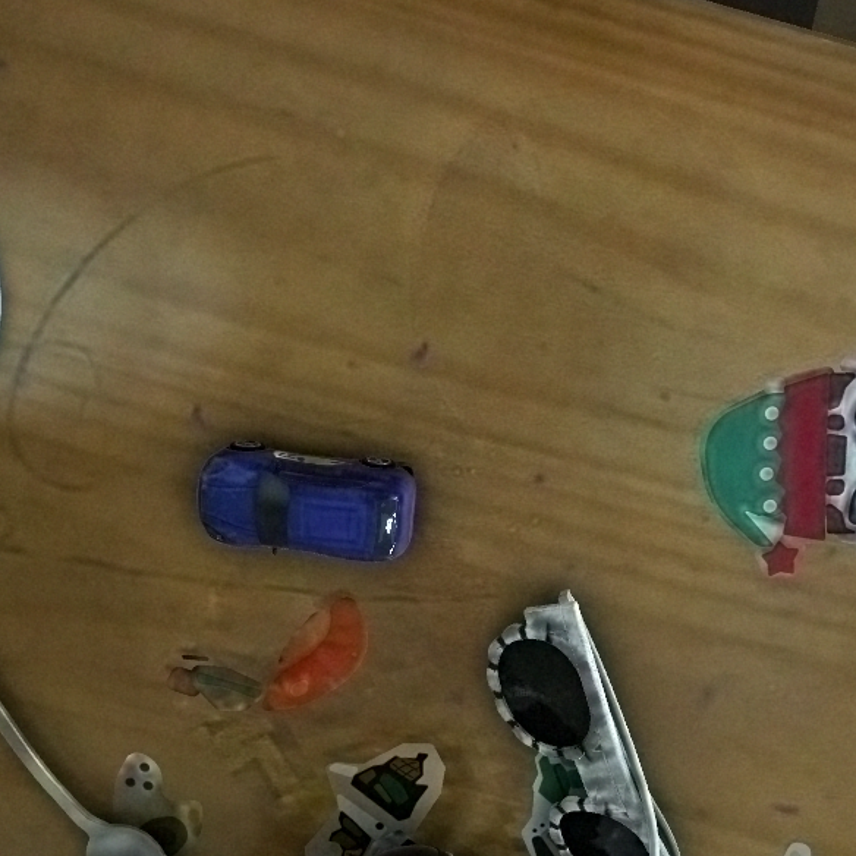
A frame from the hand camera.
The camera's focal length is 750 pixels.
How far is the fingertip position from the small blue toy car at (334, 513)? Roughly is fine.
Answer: 16 cm.
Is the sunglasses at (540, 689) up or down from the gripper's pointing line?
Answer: Down.
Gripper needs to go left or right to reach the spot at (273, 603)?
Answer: Left.
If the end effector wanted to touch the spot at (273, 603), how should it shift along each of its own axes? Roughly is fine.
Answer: Left 8 cm / down 5 cm / forward 17 cm.
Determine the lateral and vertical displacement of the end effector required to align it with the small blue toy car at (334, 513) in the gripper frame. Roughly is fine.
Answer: Left 5 cm / down 1 cm.
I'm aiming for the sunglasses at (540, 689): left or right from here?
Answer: Right.
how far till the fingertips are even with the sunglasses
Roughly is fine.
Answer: 16 cm.
